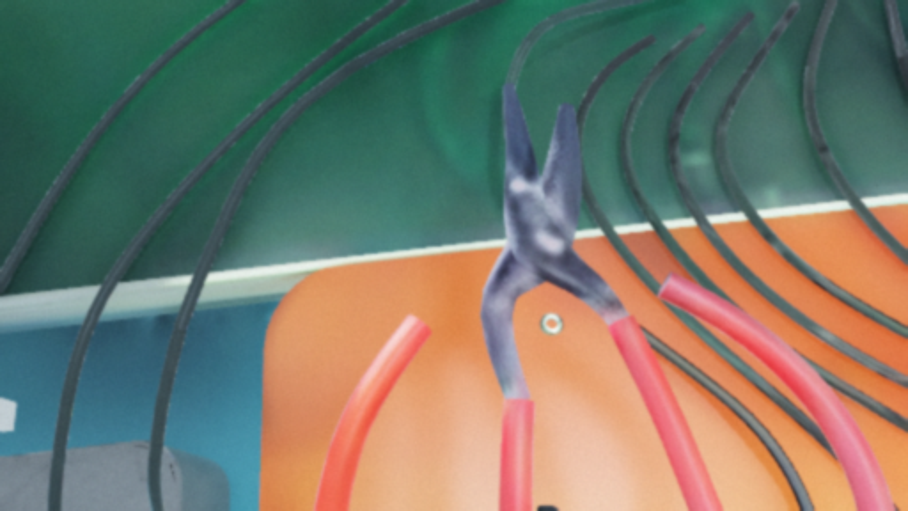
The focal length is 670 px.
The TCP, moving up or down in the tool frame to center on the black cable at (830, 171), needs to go 2.6 cm up.
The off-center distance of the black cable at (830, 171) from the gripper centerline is 13.6 cm right.
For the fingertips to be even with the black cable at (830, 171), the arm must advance 13.6 cm.
